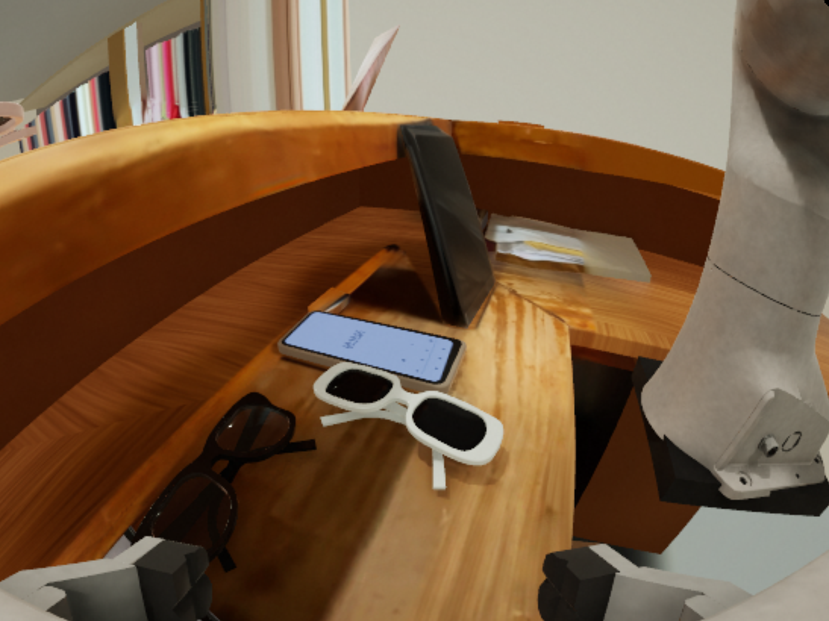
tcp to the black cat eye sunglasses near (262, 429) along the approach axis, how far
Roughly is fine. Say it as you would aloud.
twenty centimetres
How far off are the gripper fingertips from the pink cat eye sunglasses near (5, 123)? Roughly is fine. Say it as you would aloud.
twenty-four centimetres
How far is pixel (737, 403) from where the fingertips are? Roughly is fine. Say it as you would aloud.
twenty-eight centimetres
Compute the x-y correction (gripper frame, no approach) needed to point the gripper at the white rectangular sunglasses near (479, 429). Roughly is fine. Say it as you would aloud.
eight centimetres to the right / one centimetre up
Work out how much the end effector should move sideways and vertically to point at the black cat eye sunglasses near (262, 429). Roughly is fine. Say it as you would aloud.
eight centimetres to the left / one centimetre up
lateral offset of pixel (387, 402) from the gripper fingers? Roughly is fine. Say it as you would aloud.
one centimetre to the right
